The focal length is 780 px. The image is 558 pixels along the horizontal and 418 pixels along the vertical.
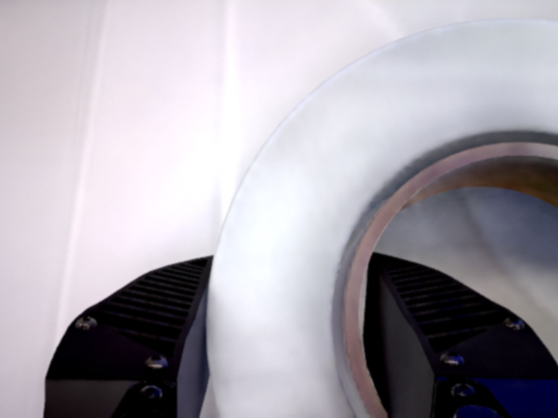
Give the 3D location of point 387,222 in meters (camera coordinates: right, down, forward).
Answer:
(0.024, 0.003, 0.177)

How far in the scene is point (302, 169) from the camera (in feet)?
0.582

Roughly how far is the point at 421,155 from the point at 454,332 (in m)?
0.048

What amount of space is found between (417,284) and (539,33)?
6.7 cm

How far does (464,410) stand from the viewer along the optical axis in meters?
0.120

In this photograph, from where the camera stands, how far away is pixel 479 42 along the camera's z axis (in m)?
0.184

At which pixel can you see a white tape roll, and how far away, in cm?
[434, 117], 18.1 cm

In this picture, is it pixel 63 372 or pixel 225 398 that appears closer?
pixel 63 372

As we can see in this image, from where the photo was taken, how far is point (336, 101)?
0.181 m

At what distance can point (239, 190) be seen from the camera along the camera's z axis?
0.577ft

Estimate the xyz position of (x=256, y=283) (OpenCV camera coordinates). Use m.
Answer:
(-0.005, 0.017, 0.172)

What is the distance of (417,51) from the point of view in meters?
0.183

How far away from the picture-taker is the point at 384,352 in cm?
17.1

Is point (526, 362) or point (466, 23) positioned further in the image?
point (466, 23)

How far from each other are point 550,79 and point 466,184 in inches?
1.46

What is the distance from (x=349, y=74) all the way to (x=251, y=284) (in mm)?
54

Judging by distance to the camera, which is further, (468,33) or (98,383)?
(468,33)

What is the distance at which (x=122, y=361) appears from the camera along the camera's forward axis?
136mm
